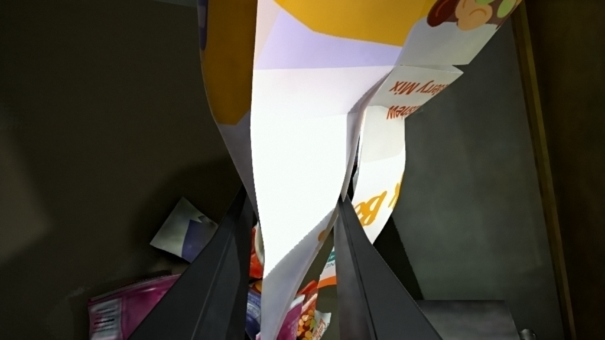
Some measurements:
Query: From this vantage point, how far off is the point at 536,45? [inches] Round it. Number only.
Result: 16
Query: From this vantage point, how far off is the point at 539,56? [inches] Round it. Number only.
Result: 16
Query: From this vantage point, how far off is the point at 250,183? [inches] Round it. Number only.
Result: 3
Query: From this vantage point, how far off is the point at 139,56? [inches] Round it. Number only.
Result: 11
